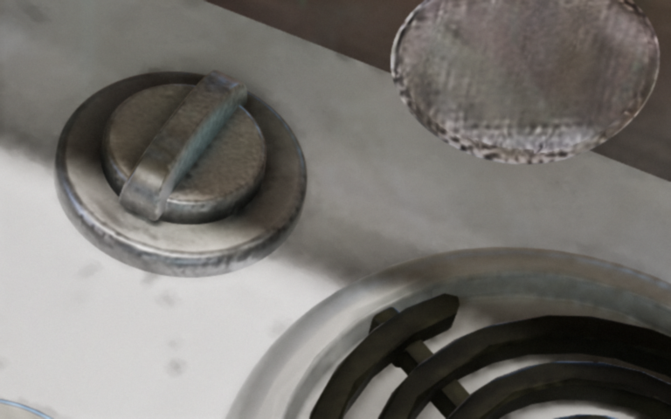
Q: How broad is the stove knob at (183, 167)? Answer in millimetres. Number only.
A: 35
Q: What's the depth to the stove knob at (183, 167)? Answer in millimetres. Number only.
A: 385
